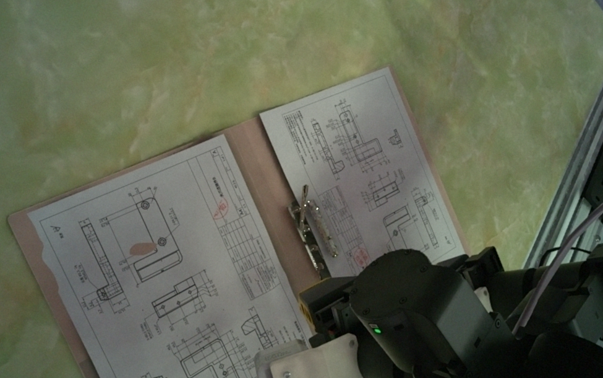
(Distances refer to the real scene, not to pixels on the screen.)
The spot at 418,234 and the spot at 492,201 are 6 inches apart.
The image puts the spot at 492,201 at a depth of 32 inches.
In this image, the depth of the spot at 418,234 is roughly 29 inches.
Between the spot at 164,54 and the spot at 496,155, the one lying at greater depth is the spot at 496,155.
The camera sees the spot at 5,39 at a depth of 21 inches.
